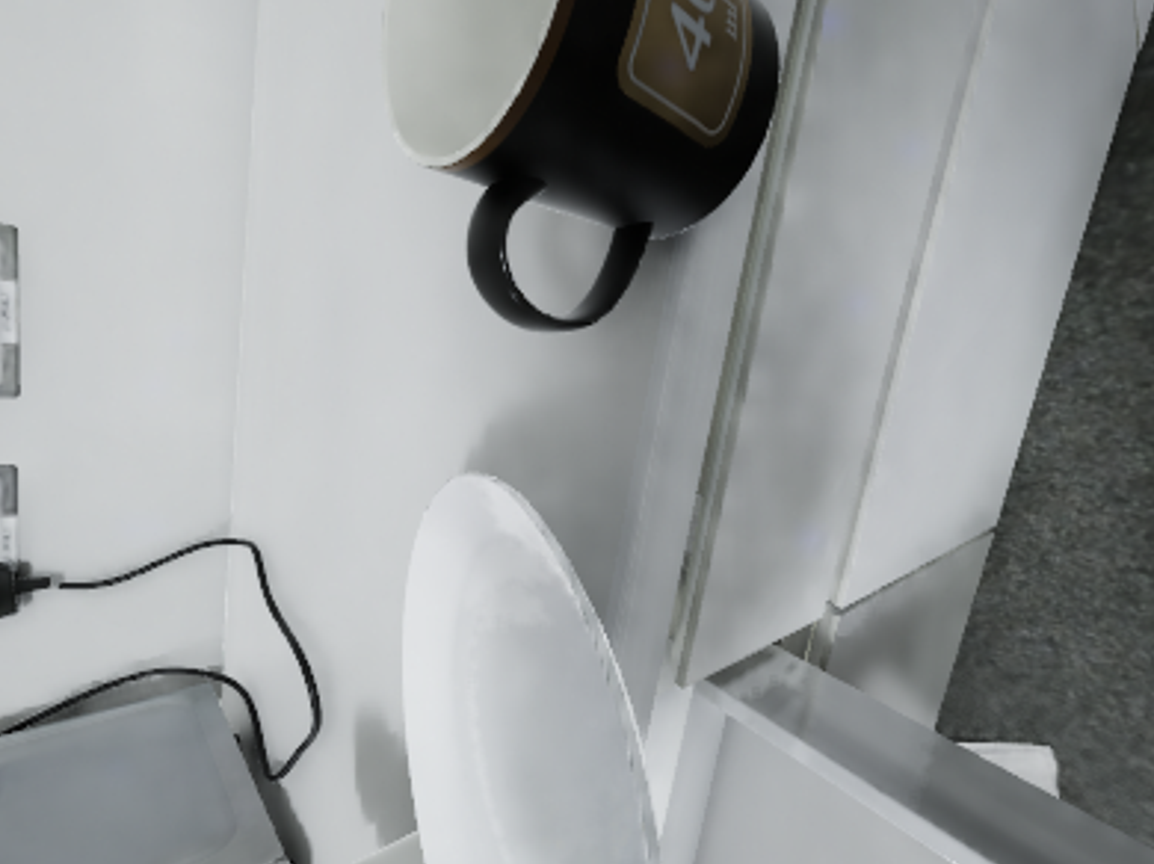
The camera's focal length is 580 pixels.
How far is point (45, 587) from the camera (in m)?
0.54
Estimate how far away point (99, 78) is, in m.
0.49
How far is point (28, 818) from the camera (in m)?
0.46
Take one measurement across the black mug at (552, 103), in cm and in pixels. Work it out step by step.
Actual span ≈ 12.0 cm
Endpoints: (385, 103), (775, 103)
Apparent span = 775 − 385 = 390 px
